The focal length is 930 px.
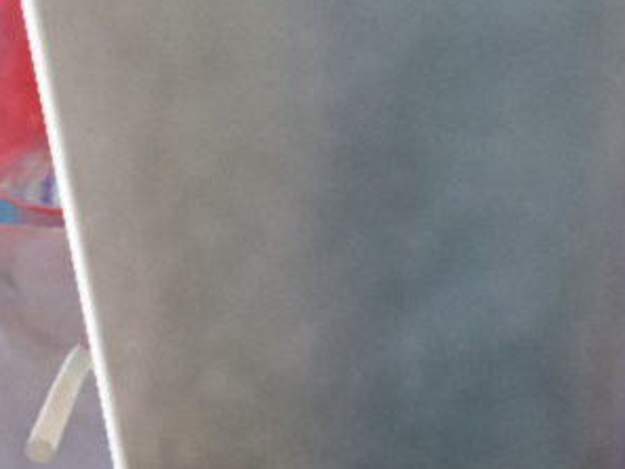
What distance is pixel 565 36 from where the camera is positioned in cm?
7.9

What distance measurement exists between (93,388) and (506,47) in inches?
18.09

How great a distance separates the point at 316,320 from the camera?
9.3 centimetres

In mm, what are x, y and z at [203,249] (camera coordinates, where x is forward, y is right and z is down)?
(90, -10, 1)

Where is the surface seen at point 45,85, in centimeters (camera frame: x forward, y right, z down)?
(8.6, -2.4, -1.3)

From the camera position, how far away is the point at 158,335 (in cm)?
9.5

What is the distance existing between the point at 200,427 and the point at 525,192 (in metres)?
0.043

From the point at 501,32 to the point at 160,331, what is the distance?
4.4 cm

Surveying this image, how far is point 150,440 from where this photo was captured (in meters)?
0.101

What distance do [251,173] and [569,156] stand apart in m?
0.029

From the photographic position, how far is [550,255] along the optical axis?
3.48 inches

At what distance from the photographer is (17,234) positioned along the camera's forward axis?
1.812ft

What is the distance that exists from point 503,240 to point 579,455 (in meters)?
0.028

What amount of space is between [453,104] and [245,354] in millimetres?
33

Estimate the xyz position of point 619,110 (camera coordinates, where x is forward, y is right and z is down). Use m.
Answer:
(0.082, 0.028, -0.011)

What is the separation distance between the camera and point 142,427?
0.100 m

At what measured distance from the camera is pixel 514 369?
0.309ft

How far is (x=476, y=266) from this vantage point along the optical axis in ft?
0.293
